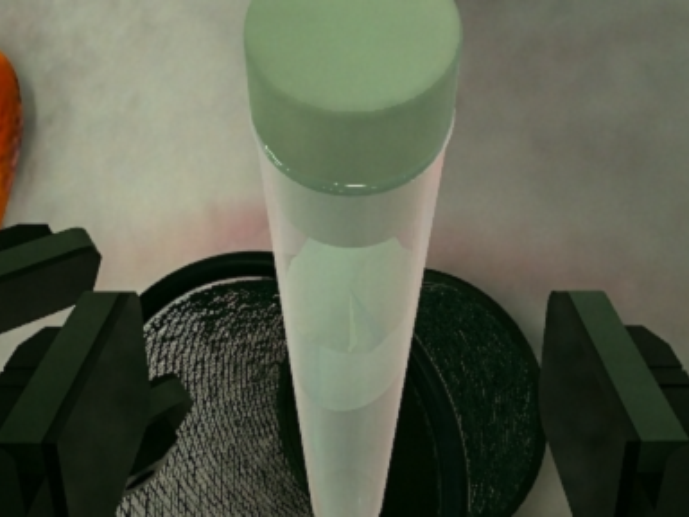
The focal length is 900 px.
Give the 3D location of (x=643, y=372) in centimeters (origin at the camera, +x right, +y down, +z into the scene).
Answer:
(3.5, 1.3, 10.5)

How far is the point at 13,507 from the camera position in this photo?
83mm

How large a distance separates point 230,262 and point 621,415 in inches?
4.12

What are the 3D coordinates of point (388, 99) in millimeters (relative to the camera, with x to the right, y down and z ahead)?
(4, -14, 78)

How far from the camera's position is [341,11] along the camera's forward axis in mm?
82

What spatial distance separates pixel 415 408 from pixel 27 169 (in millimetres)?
172

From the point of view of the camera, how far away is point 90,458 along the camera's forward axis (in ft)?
0.345

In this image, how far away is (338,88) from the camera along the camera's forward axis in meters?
0.079

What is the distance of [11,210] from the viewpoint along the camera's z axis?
1.105 feet

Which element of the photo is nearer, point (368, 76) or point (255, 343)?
point (368, 76)

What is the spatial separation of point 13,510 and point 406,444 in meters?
0.193

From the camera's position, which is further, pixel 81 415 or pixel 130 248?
pixel 130 248

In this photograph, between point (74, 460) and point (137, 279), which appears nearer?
point (74, 460)

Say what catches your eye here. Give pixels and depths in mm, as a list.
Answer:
- orange lanyard (2,160): 331 mm
- slender cylinder (345,340): 124 mm

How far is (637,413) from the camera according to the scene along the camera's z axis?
0.097 metres

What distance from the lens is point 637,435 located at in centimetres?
9.4

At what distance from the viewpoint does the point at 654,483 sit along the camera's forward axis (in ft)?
0.305

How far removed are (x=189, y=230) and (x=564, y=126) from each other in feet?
0.419
